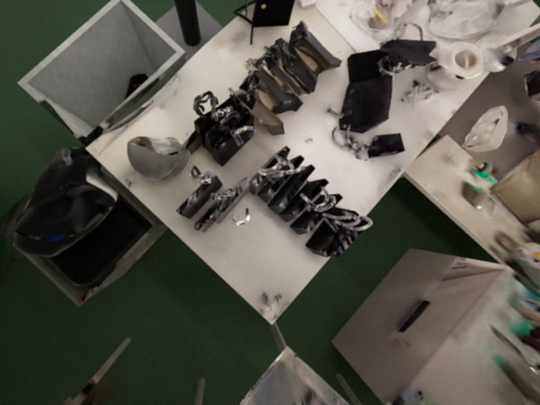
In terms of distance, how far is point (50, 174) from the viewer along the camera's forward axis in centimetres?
90.6

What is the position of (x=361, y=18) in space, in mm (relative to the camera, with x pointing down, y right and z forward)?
(-1007, 475, 1277)

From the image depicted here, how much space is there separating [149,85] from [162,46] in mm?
318

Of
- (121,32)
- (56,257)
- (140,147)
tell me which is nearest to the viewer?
(140,147)

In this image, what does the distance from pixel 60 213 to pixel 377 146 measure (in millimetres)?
1589

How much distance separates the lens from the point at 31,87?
1017mm

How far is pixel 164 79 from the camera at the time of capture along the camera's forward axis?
1.22 metres

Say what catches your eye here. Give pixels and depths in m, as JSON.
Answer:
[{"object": "dark handbag", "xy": [205, 217], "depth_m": 0.897}, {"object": "black handbag", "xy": [283, 10], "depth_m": 1.129}]

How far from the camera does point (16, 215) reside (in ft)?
3.52

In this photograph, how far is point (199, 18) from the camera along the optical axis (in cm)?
159.7

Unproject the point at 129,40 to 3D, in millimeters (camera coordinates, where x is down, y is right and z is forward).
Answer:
(-1106, -963, 1353)

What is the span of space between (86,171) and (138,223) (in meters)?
0.38

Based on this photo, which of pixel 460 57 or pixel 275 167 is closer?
pixel 275 167

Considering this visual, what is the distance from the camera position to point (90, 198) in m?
0.92

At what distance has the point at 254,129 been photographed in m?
0.90

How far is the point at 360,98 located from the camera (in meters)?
1.18

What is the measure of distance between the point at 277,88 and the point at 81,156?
110.0 cm

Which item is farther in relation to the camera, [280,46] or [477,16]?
[477,16]
